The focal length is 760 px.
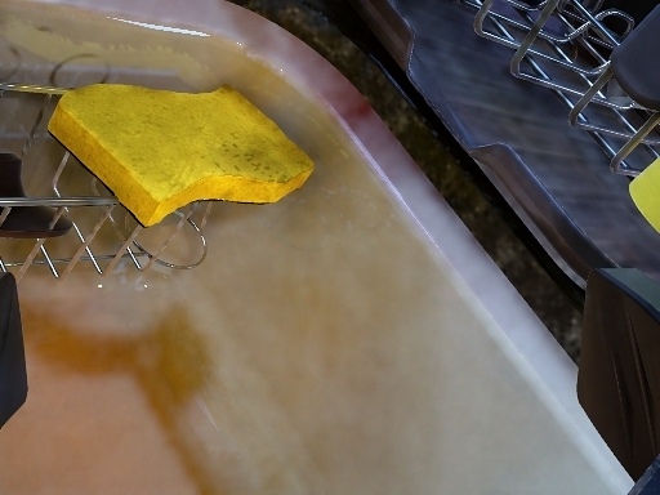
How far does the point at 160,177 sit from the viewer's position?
0.319 meters

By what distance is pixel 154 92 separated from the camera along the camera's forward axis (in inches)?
14.54

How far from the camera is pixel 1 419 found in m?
0.109

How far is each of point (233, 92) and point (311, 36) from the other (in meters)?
0.054

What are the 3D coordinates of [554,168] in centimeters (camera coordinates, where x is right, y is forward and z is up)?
(12.9, 43.4, 4.5)

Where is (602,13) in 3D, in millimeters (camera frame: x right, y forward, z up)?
(173, 480, 149)

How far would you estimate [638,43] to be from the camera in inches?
12.81

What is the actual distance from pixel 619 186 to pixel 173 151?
29.8 cm

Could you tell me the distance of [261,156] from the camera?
37.5cm

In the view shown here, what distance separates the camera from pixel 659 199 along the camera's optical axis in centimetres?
29.2

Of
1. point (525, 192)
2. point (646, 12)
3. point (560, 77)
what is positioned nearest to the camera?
point (525, 192)

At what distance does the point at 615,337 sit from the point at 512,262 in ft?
0.895

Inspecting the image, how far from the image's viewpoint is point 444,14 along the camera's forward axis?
521 mm

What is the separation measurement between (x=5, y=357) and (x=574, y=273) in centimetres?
28.3

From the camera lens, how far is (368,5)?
411mm

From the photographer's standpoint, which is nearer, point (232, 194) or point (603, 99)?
point (232, 194)

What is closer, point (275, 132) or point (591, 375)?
point (591, 375)
